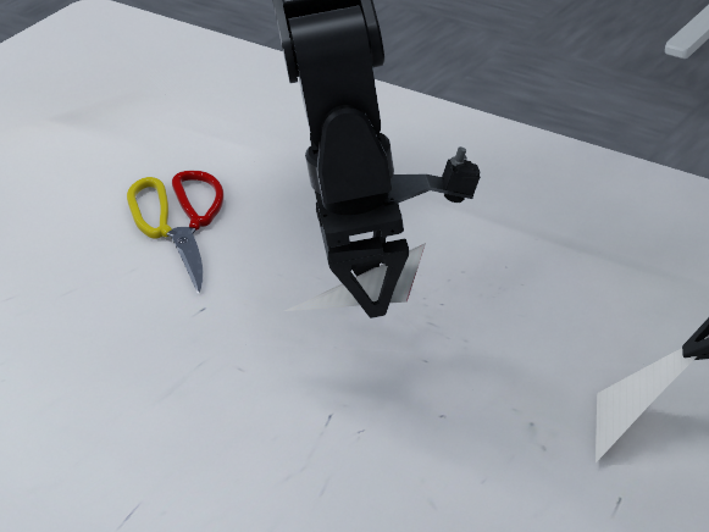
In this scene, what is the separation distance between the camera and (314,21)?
45.99 inches

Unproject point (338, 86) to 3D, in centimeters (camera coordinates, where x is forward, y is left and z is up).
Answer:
(117.5, 1.2, 14.1)

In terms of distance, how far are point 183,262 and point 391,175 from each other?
1.084 ft

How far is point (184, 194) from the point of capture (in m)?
1.577

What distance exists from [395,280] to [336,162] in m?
0.122

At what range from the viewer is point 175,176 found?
1605 mm

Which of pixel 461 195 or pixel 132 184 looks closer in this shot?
pixel 461 195

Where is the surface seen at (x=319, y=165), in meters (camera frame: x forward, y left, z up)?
(1.201, 0.028, 0.081)

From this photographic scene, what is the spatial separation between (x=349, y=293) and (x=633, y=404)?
0.263 m

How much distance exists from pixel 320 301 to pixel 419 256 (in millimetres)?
99

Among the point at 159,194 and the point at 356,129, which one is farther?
the point at 159,194

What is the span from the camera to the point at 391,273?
49.22 inches

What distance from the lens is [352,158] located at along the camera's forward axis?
3.931 feet

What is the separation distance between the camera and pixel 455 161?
1.254 m

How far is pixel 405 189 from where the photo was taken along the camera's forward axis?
1.253 m

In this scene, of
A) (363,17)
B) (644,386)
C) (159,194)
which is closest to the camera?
(363,17)

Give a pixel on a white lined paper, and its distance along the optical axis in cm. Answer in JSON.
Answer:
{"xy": [611, 410], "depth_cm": 126.2}

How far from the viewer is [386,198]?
1.247 metres

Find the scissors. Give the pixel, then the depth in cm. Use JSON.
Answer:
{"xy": [190, 258], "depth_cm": 148.9}
